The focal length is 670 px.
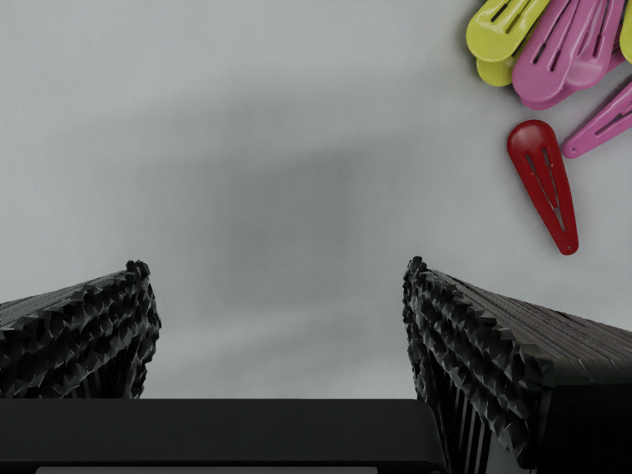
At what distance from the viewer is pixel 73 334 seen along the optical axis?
0.334ft

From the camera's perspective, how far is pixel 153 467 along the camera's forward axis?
58 millimetres

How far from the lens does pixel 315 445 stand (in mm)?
60

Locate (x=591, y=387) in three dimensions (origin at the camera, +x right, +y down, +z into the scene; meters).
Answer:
(0.028, 0.015, 0.068)

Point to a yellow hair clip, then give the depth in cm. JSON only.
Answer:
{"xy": [490, 44], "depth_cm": 16.6}

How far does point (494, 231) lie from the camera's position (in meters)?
0.20

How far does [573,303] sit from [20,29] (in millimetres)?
176

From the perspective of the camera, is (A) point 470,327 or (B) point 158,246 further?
(B) point 158,246

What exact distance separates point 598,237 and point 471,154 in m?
0.05

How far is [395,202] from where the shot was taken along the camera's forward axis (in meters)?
0.19

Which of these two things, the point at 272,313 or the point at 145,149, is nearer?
the point at 145,149

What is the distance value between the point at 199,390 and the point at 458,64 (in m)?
0.13

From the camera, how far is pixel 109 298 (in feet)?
0.38

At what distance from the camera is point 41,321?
90mm

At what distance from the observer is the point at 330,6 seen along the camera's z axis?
0.17 meters

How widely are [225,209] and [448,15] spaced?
8.0cm

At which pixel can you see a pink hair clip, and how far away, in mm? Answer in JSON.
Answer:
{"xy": [583, 140], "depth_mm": 183}

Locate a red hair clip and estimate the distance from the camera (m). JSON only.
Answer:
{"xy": [520, 141], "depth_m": 0.184}

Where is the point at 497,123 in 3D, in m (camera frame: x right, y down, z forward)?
(0.050, -0.031, 0.185)

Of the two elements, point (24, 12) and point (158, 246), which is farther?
point (158, 246)
